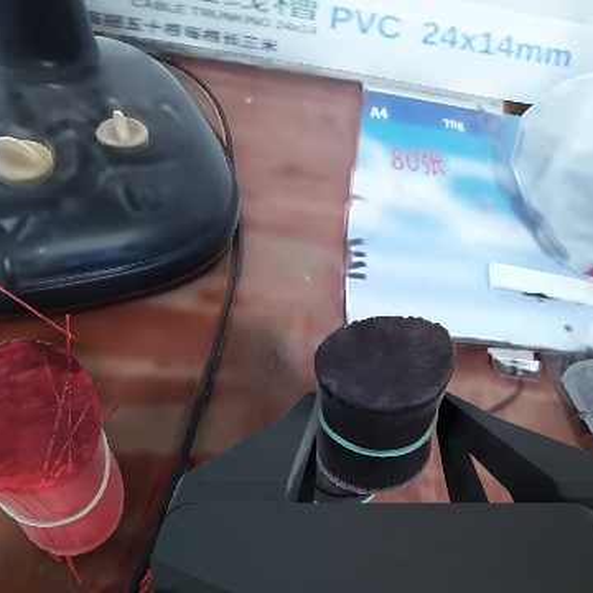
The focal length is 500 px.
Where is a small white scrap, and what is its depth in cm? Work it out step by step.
Position in the image: (534, 374)
Edges: (495, 366), (540, 371)
Apparent size = sqrt((540 - 495)^2 + (371 - 366)^2) = 45 px
Physical size: about 2.9 cm
Distance = focal length * physical size / apparent size = 500 * 2.9 / 45 = 32.2 cm
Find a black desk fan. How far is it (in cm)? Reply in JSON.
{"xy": [51, 134], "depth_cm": 29.3}
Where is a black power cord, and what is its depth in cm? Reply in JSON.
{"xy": [214, 348], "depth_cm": 28.7}
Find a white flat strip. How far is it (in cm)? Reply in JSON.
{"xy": [519, 279], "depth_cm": 35.5}
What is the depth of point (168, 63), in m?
0.469
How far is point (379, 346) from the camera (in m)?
0.140
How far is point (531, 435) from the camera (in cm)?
11.1
